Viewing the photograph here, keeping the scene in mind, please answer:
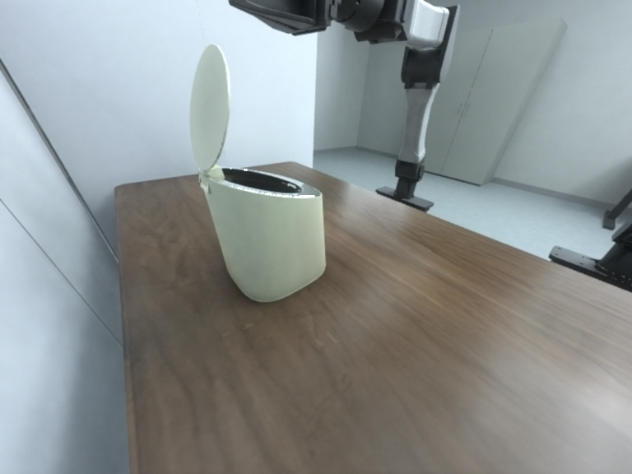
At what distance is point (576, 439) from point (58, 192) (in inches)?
32.54

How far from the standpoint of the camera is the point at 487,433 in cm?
17.4

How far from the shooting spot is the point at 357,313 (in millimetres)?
267

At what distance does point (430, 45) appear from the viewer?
43.1 centimetres

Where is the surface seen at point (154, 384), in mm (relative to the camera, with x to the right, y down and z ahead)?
(-147, 134, 192)

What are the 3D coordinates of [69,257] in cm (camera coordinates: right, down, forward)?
(-41.1, 3.5, 35.3)

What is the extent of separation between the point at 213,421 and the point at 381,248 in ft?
1.068

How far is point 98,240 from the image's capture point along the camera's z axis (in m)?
0.572

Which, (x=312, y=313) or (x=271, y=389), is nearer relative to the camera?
(x=271, y=389)

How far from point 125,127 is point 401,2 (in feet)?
2.209

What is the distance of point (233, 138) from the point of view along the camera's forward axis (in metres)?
0.732

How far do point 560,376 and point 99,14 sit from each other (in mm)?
976

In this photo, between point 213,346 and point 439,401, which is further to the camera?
point 213,346

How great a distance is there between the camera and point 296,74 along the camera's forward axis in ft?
2.530

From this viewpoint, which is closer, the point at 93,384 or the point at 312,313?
the point at 312,313

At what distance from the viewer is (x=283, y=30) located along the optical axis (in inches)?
9.12

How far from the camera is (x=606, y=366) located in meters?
0.224

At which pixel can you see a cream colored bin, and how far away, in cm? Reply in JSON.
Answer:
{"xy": [279, 230], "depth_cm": 22.7}
